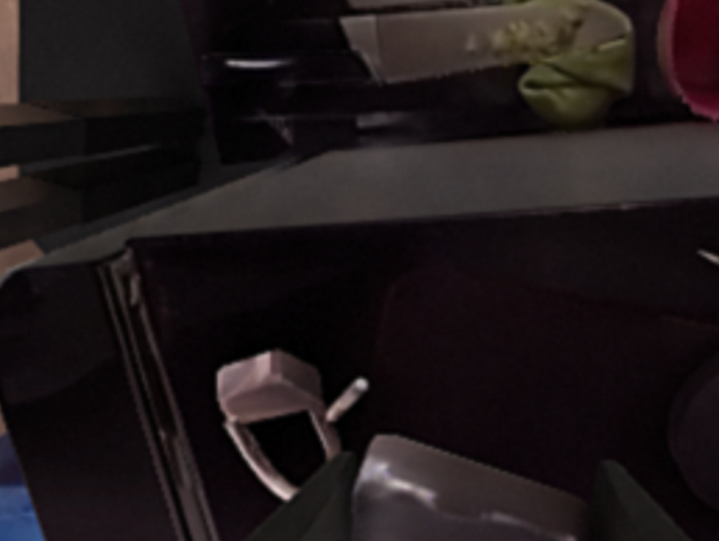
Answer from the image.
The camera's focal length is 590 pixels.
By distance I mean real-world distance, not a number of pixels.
Distance (the point at (68, 280), the point at (101, 76))	1078 millimetres
Distance (the point at (477, 135), the point at (528, 65))	63 millimetres
Distance (the point at (263, 497), the point at (215, 461))	24 millimetres
the point at (215, 461) range from camera	244 millimetres
